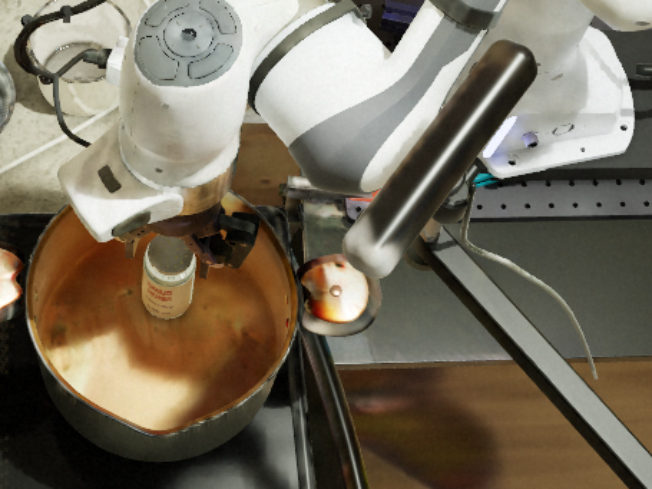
<question>Quick check: how far is the surface at x=181, y=399 from the surface at x=247, y=175? Use meters.</question>
<answer>approx 1.21 m</answer>
<question>Give an estimate of the distance between the surface at x=272, y=409 and the surface at x=381, y=115. Use meters.</question>
<answer>0.44 m or so.</answer>
<question>Which would the camera see as farther away: the surface at x=247, y=175 or the surface at x=116, y=277?</question>
<answer>The surface at x=247, y=175 sits farther back.</answer>
<question>hey which is further back, the surface at x=272, y=409 or the surface at x=419, y=92</question>
<answer>The surface at x=272, y=409.</answer>
<question>farther from camera: the surface at x=523, y=125 than the surface at x=381, y=115? (Y/N)</question>
<answer>Y</answer>
